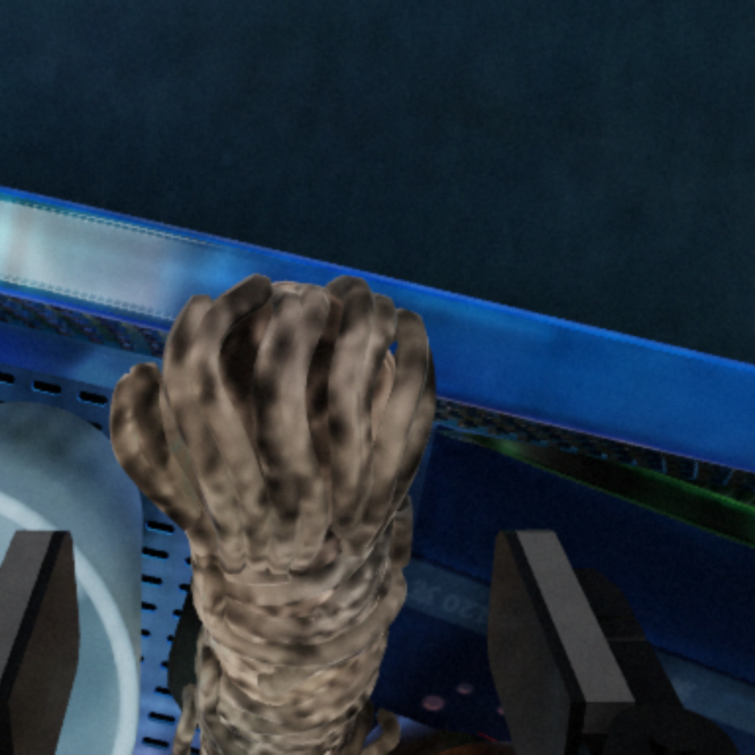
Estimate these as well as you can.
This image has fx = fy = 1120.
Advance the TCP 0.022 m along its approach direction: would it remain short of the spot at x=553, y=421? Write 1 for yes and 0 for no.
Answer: 1
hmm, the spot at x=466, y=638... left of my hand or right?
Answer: right
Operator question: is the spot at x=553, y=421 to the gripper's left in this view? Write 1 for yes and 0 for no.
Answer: 0
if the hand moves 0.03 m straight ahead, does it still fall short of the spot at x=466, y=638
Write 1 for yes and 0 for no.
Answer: 1
